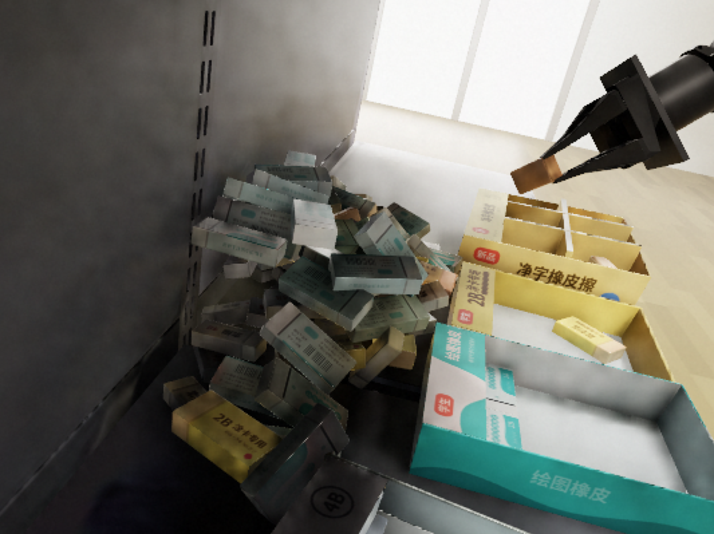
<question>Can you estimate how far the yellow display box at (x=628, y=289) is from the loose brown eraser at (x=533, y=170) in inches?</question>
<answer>I'd say 5.6in.</answer>
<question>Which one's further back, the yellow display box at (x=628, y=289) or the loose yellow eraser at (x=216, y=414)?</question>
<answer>The yellow display box is farther.</answer>
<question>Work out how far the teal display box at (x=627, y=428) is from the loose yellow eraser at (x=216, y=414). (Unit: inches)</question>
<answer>10.5in</answer>
